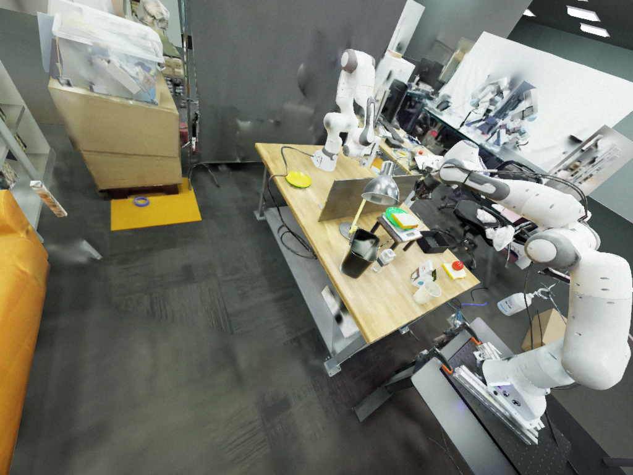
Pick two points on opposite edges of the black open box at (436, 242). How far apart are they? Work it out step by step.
Actual size ≈ 20.0 cm
Edge pixels: (416, 242), (448, 242)
Apparent size = 448 - 416 = 32 px
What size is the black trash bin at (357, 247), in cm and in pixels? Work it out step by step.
Actual size ≈ 24.4 cm
Edge pixels: (351, 278), (369, 232)
Apparent size = √((369 - 351)² + (278 - 232)²) = 49 px
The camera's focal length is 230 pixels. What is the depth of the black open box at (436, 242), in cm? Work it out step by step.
Depth = focal length × actual size / apparent size = 230 × 20.0 / 32 = 143.8 cm
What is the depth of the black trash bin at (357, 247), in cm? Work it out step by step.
Depth = focal length × actual size / apparent size = 230 × 24.4 / 49 = 114.5 cm
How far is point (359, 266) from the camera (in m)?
1.033
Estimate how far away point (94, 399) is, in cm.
109.6
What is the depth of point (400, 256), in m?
1.324
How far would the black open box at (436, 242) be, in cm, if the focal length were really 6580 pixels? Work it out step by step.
Depth = focal length × actual size / apparent size = 6580 × 20.0 / 32 = 4112.5 cm
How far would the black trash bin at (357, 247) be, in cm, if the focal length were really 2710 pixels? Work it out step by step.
Depth = focal length × actual size / apparent size = 2710 × 24.4 / 49 = 1349.5 cm
